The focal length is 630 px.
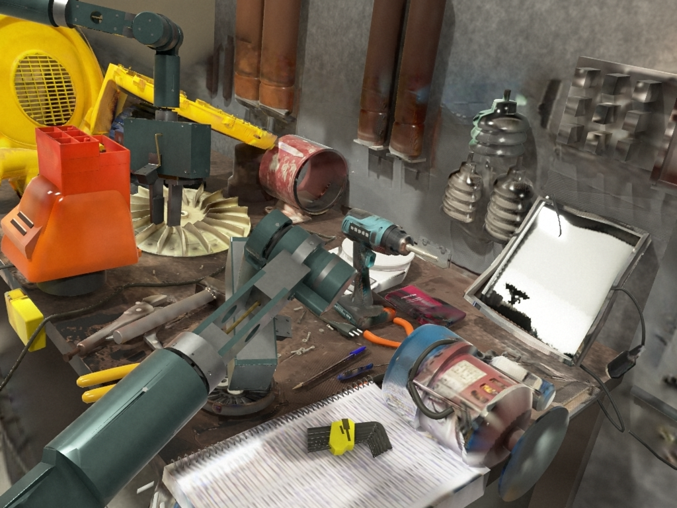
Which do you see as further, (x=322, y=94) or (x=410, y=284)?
(x=322, y=94)

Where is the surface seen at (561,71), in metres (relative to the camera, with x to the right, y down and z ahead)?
(0.355, -0.290, 0.999)

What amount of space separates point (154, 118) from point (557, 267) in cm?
88.8

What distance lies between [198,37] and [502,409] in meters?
1.335

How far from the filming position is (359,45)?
4.277ft

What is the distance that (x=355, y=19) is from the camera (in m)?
1.298

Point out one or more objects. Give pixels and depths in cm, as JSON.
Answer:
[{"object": "yellow blower housing cover", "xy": [123, 86], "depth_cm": 125.8}, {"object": "black power cord", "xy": [112, 296], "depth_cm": 99.1}, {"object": "teal cordless drill", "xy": [383, 233], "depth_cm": 92.7}, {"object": "rectangular framed panel", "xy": [570, 290], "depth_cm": 97.0}, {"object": "orange plastic housing", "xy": [75, 239], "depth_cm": 91.4}]

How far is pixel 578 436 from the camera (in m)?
1.043

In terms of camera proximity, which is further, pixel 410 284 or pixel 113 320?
pixel 410 284

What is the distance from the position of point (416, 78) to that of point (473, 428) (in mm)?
693

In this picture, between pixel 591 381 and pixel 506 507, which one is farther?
pixel 506 507

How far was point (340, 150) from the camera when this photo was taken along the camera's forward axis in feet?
4.635

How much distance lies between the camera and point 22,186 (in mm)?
1265

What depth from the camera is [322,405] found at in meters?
0.773

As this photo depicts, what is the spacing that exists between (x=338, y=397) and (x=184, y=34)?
3.894 ft

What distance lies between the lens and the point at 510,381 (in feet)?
2.340

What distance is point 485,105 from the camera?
111.4cm

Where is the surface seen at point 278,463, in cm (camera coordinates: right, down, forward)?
(-6.5, 22.7, 68.1)
